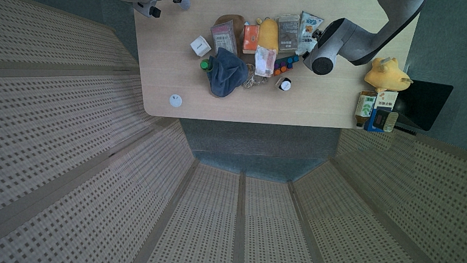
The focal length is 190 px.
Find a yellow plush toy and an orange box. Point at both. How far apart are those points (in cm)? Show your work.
Yellow plush toy: at (387, 77), depth ≈ 89.0 cm
Orange box: at (251, 41), depth ≈ 81.4 cm
Gap in the image plane ≈ 66.2 cm
Depth gap = 89.0 − 81.4 = 7.6 cm
Distance = √(gap in the image plane² + depth gap²) = √(66.2² + 7.6²) = 66.6 cm
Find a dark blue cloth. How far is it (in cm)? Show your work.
Pixel: (223, 66)
Opposite edges: (210, 84), (238, 58)
Apparent span = √((238 − 210)² + (84 − 58)²) = 38 px
Real span ≈ 19.2 cm
Distance from the camera = focal length × real span / apparent span = 190 × 19.2 / 38 = 96.0 cm
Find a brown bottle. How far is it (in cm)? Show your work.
Pixel: (361, 116)
Opposite edges: (360, 122), (369, 90)
Apparent span = √((369 − 360)² + (122 − 90)²) = 33 px
Real span ≈ 16.7 cm
Distance from the camera = focal length × real span / apparent span = 190 × 16.7 / 33 = 96.2 cm
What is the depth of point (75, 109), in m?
0.892
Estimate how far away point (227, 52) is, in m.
0.888
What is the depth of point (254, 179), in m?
1.959
